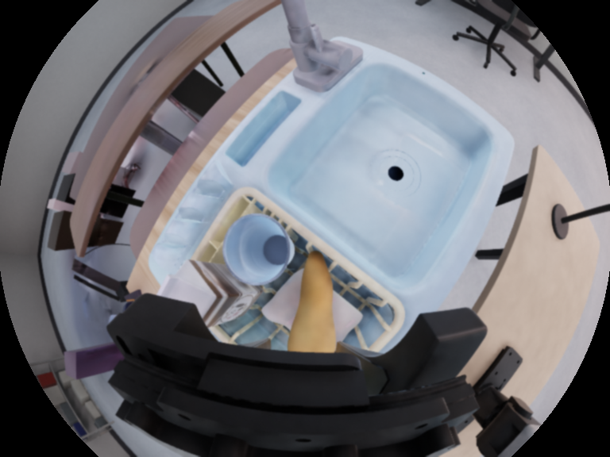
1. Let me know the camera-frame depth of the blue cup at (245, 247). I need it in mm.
170
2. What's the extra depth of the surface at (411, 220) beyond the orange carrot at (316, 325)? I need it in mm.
53
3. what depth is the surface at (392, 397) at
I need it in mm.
30
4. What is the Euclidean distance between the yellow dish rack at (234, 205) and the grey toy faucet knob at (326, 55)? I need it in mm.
161
